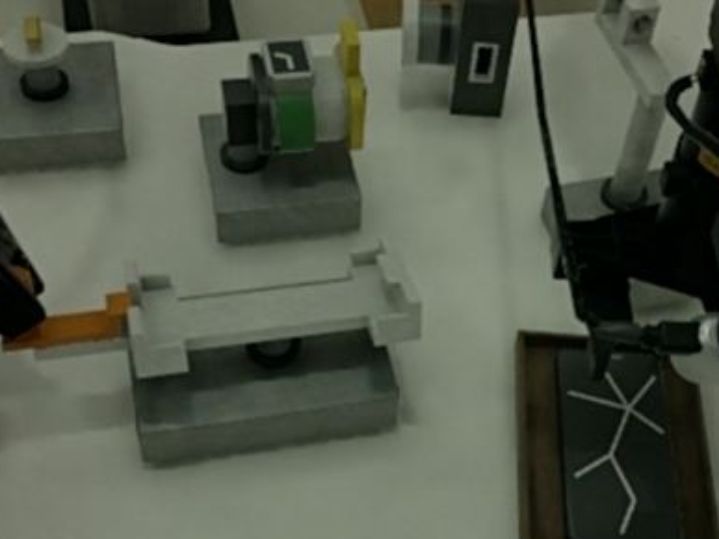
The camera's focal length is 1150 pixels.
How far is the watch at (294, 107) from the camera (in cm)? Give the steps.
Real span ≈ 6.1 cm
Endpoints: (284, 37), (301, 150)
Span in pixels = √((301 - 284)² + (150 - 37)²) = 114 px
Distance = focal length · real span / span in pixels = 1150 · 6.1 / 114 = 61.5 cm
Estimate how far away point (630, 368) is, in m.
0.622
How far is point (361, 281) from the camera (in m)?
0.586
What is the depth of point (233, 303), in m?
0.567
